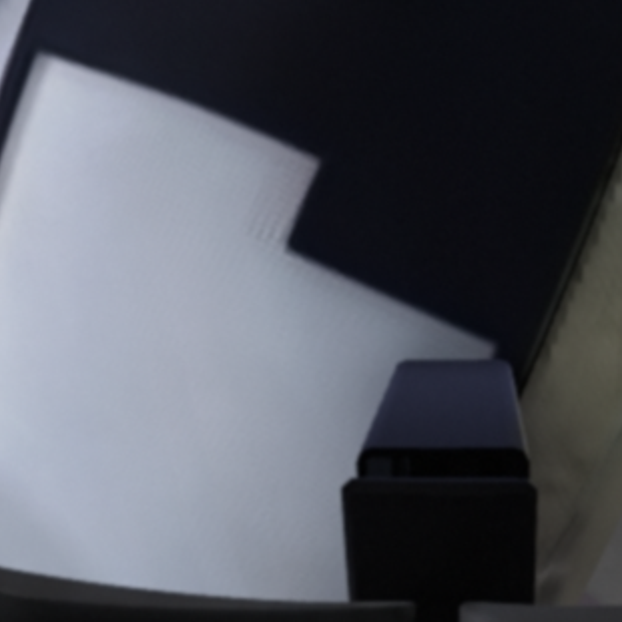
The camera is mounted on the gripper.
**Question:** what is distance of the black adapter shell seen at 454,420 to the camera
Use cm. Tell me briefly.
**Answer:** Looks like 10.5 cm.

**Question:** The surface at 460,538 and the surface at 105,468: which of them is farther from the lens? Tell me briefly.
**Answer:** The surface at 105,468 sits farther back.

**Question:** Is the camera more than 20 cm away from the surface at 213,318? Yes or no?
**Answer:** no

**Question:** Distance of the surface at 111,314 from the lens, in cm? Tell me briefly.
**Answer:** Roughly 15.8 cm.

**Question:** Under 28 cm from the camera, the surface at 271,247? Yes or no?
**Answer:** yes

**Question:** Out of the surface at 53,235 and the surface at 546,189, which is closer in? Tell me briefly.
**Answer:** Looks like the surface at 546,189.

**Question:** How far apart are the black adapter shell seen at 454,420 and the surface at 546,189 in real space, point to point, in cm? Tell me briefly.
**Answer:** Straight line: 5.4 cm.

